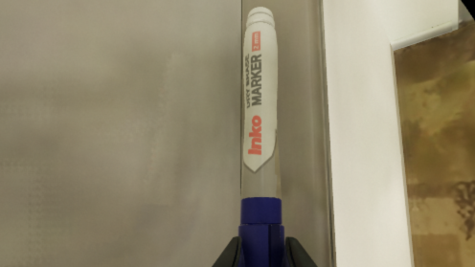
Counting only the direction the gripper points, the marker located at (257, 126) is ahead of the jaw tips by 30 millimeters.
